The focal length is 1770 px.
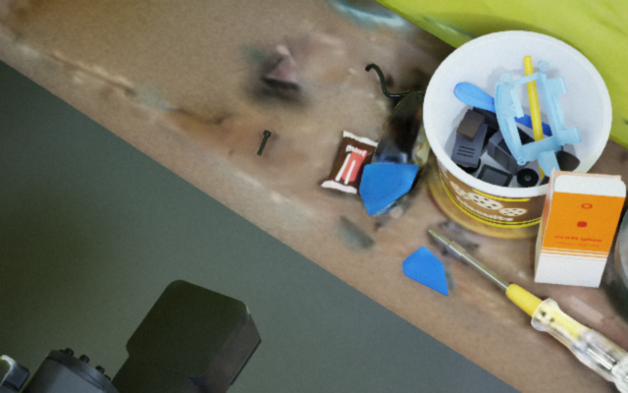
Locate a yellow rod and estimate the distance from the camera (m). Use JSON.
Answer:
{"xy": [534, 114], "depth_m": 1.092}

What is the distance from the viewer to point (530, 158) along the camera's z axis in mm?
1084

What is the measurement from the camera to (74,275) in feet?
3.568

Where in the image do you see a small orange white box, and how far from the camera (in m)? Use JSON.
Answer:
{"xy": [571, 224], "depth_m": 1.003}

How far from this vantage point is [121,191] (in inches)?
43.82

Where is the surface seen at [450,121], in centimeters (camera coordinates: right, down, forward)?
(8.6, -4.7, 111.7)

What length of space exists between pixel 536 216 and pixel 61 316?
29.5cm

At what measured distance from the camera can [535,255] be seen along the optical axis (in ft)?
3.564

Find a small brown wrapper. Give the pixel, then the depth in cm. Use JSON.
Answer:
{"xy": [359, 150], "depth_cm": 111.9}

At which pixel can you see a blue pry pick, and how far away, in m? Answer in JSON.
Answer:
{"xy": [374, 187], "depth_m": 1.100}

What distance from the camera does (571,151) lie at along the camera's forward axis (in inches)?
43.98

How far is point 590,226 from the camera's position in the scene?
3.291ft

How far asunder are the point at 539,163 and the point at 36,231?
1.028 feet

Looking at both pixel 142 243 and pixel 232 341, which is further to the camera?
pixel 142 243

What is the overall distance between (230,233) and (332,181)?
0.236ft

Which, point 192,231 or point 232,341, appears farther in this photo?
point 192,231

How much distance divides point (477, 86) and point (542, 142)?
0.174 feet

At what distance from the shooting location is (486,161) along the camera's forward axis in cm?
111.6

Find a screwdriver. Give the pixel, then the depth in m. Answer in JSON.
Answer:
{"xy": [567, 334], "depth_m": 1.049}

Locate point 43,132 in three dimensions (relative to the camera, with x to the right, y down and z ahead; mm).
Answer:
(-173, -41, 1134)

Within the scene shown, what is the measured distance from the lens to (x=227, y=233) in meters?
1.098

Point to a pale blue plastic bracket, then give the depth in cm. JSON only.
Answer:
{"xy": [548, 157], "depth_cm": 107.3}

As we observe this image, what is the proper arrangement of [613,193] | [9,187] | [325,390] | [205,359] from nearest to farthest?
[205,359]
[613,193]
[325,390]
[9,187]
